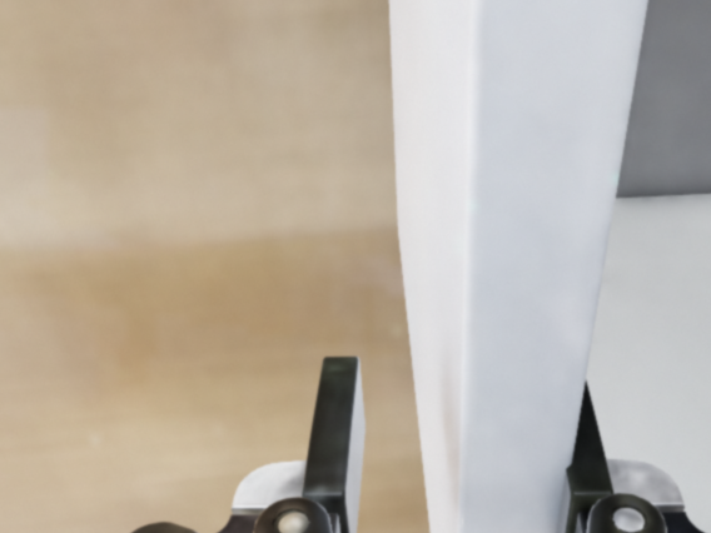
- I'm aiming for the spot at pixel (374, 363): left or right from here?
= left
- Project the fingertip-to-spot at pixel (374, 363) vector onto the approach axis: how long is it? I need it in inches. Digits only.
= 12.5
